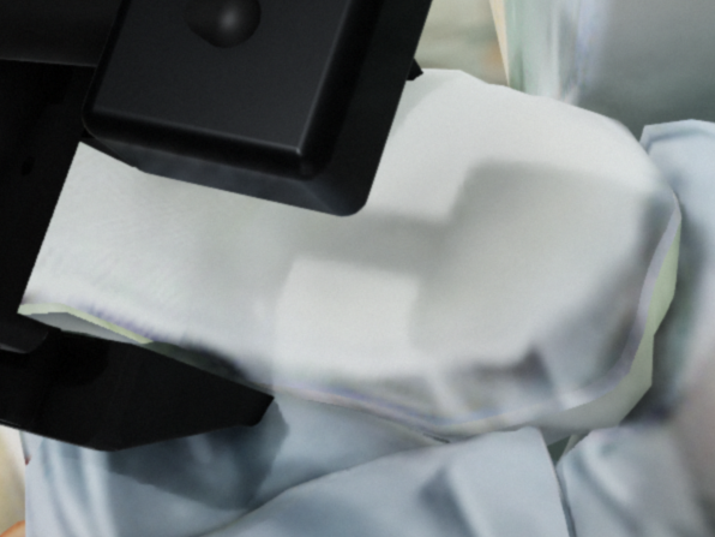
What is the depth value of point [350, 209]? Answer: 24.3 centimeters
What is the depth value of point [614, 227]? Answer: 31.6 centimeters
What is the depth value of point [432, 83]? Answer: 36.7 centimeters
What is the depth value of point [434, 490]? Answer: 31.4 centimeters
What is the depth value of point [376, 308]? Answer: 32.9 centimeters
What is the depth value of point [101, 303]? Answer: 37.4 centimeters
